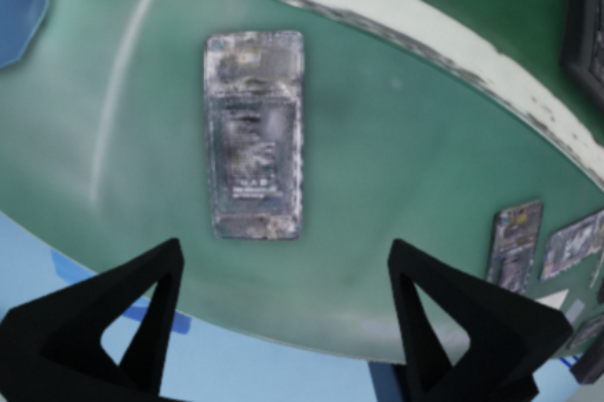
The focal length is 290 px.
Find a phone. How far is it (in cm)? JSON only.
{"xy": [253, 208], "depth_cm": 22.6}
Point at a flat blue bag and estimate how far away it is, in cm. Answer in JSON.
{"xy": [24, 6], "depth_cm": 16.9}
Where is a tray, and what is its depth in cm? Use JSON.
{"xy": [579, 54], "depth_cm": 16.9}
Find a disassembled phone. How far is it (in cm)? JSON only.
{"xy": [508, 269], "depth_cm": 24.2}
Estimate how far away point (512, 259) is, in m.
0.24
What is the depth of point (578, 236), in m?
0.23
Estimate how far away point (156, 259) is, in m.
0.09
